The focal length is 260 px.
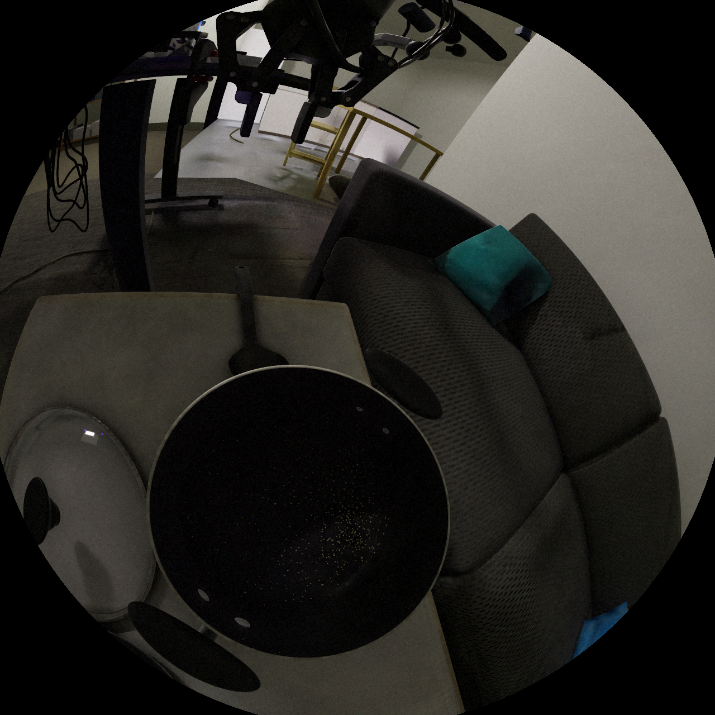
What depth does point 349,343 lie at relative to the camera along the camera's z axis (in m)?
0.383

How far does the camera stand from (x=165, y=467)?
12.5 centimetres

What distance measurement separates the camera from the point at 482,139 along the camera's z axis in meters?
0.892

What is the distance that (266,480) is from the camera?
0.231 meters

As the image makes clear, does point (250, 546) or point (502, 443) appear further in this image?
point (502, 443)

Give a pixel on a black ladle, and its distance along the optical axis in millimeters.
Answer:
(250, 351), 294 millimeters

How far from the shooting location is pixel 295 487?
0.240m

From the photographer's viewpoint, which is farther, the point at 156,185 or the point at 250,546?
the point at 156,185

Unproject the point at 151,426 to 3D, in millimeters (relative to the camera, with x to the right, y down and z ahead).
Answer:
(-218, 73, 202)

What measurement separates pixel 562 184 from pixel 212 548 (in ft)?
4.560

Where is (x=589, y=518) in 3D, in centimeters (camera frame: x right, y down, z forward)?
(66.6, 46.1, 40.8)

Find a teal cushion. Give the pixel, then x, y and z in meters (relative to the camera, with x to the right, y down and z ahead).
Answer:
(492, 287), at (0.359, -0.187, 0.598)

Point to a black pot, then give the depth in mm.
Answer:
(269, 566), 181 mm

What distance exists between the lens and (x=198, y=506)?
18.4 centimetres

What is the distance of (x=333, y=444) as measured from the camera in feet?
0.933

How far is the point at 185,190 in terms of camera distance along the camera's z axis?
108.5 cm

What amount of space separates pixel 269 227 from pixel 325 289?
2.515ft

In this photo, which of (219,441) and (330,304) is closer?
(219,441)

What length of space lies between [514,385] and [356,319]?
16.24 inches

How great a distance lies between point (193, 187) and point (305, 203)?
77.5cm
